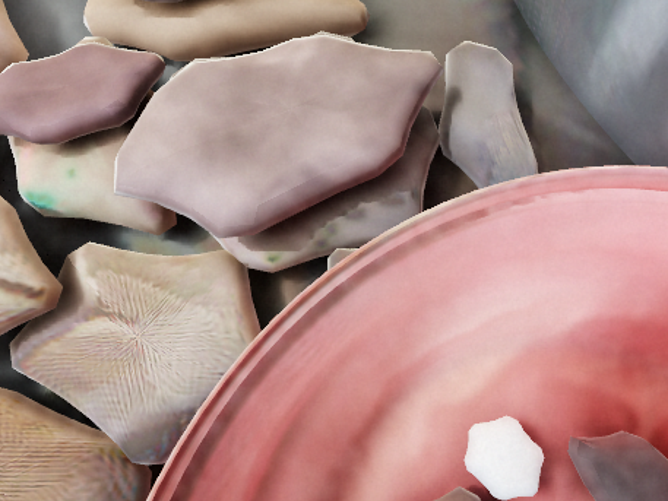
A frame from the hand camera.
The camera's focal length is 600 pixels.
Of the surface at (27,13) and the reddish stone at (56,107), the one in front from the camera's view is the reddish stone at (56,107).
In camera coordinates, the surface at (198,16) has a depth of 12.1 centimeters.
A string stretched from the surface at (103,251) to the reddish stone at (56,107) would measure 2.6 centimeters.
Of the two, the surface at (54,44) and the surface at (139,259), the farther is the surface at (54,44).
